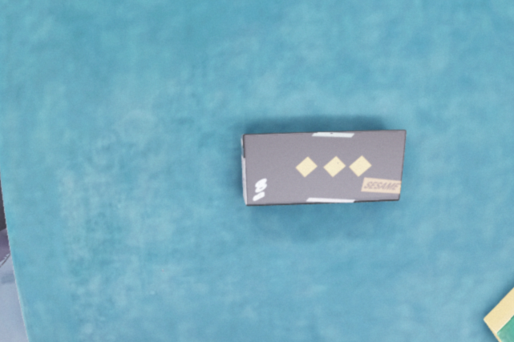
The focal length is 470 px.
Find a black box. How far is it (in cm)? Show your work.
Location: (362, 174)
Edge pixels: (242, 170), (403, 164)
Size in the image = √((403 - 242)² + (170 - 164)²) = 161 px
Real size ≈ 11.1 cm
Distance = focal length × real size / size in the image = 470 × 11.1 / 161 = 32.4 cm
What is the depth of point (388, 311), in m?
0.362
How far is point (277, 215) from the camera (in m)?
0.350
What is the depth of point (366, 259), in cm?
35.6
